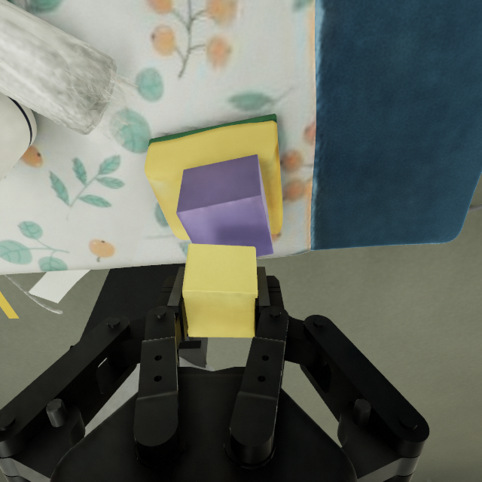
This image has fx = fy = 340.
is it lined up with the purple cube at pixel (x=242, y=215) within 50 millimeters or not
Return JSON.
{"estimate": true}
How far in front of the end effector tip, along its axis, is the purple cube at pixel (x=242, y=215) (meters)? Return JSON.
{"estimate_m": 0.039}
